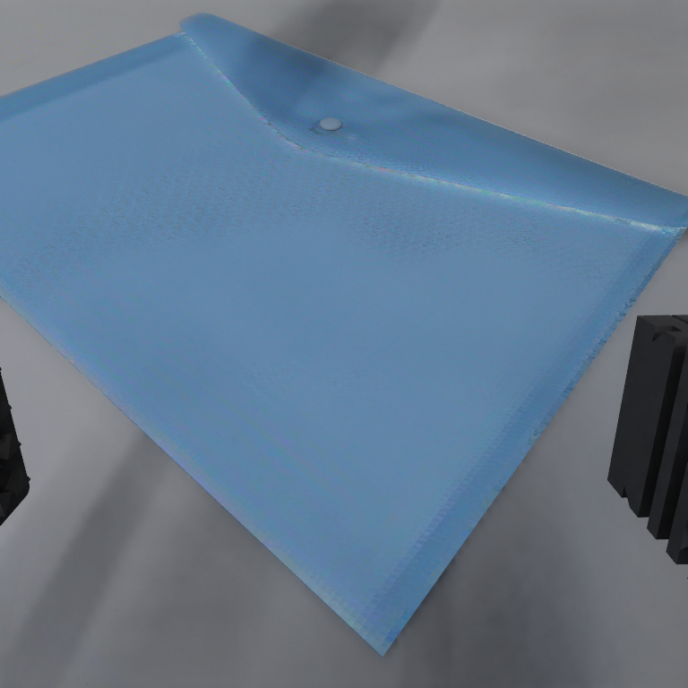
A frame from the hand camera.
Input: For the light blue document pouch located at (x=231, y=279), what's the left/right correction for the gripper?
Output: 3.9cm to the left
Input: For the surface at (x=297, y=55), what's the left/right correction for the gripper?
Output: 2.0cm to the left
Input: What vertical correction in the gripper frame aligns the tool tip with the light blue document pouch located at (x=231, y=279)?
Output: 1.7cm down
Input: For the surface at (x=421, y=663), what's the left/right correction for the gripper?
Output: 2.2cm to the right
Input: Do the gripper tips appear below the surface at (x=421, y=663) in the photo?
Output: no
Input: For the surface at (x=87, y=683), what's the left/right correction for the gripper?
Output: 5.8cm to the left
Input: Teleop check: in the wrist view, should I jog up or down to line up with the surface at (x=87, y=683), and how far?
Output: 8.7cm down
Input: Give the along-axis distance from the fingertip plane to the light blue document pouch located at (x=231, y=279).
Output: 14.4cm
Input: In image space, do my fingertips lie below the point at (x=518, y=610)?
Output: no
